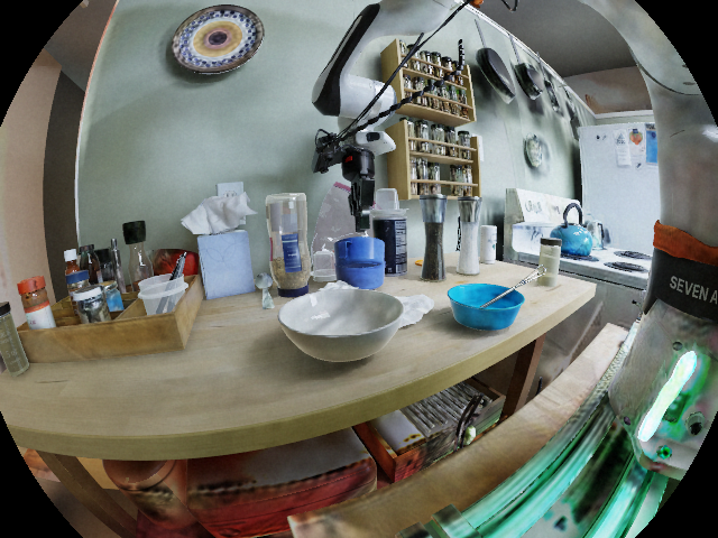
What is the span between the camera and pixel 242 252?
1.706ft

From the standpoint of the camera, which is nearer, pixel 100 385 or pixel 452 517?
pixel 452 517

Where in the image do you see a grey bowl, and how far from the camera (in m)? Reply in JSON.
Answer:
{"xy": [338, 324], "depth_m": 0.345}

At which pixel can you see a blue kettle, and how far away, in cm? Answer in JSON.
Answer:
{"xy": [570, 239], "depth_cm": 75.5}

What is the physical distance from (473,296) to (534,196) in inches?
32.08

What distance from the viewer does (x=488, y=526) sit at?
0.092m

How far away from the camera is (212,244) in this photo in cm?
48.3

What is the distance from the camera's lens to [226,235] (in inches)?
19.51

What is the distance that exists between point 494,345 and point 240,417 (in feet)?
0.936

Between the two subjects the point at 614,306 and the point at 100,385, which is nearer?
the point at 100,385

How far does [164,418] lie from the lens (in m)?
0.166

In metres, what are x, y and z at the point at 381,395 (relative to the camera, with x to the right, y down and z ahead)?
(0.021, 0.116, 0.224)

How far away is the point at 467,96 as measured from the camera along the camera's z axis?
761 millimetres

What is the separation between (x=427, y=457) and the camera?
472 mm

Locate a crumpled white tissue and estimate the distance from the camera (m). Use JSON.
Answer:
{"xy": [209, 222], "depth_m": 0.503}

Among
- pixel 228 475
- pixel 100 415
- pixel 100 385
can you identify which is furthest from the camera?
pixel 228 475

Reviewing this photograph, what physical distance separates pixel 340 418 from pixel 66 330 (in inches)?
15.46

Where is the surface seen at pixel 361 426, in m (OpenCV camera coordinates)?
(0.007, 0.384, 0.570)

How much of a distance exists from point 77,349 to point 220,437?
0.937 ft

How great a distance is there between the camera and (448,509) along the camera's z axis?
104 mm

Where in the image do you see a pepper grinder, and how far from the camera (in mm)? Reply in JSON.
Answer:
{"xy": [432, 215], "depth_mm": 541}
